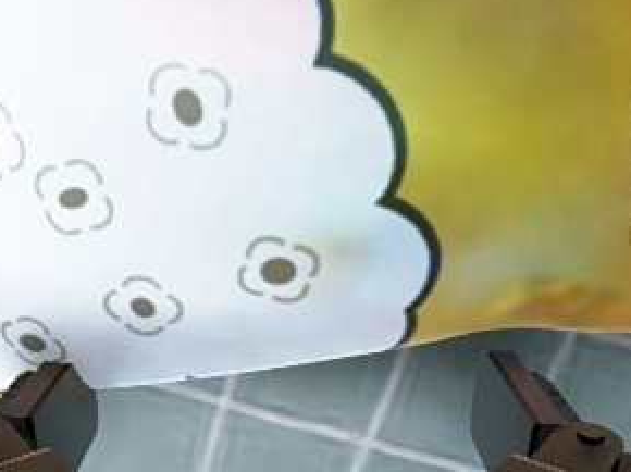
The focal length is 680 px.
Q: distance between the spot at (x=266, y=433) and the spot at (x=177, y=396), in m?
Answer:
I'd say 0.025 m.
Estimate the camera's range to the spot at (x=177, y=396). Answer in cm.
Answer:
Depth: 16.7 cm.
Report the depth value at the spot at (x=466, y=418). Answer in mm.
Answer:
About 168 mm.
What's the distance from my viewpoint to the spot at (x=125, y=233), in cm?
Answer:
Depth: 10.8 cm.
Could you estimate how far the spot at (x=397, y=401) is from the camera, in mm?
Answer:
167 mm or so.
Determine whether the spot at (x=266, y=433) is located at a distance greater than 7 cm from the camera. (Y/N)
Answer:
Y.
